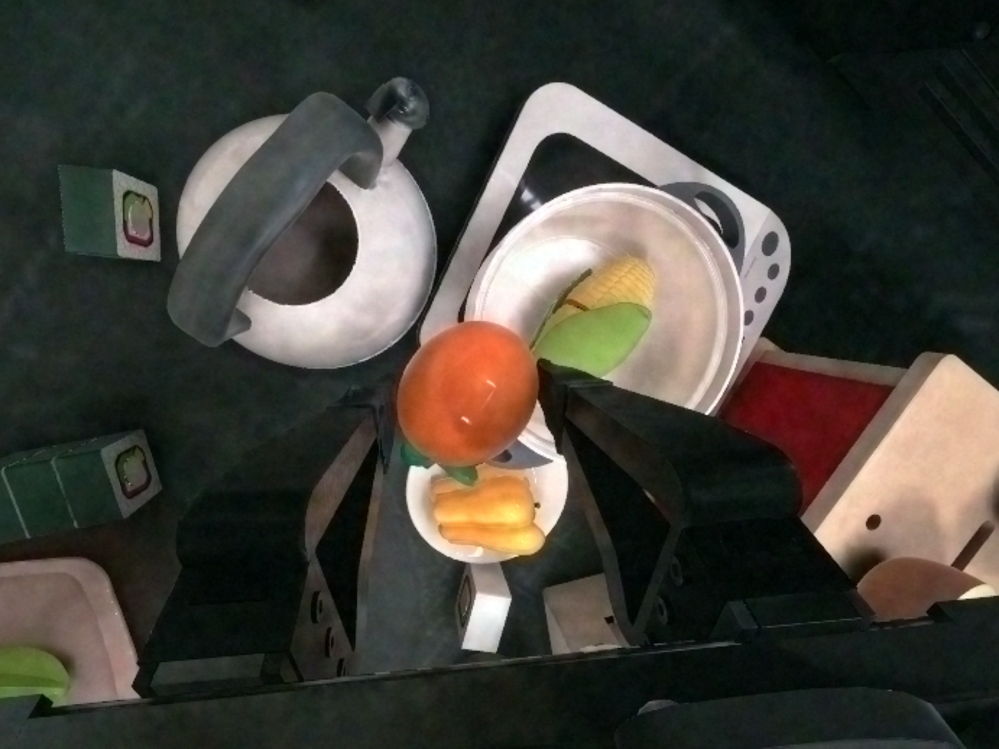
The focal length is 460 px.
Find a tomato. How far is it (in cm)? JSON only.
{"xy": [463, 367], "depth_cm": 12.2}
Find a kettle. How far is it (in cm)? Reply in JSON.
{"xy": [336, 237], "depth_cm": 24.6}
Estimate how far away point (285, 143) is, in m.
0.129
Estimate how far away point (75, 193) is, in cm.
19.7
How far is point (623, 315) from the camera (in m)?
0.191
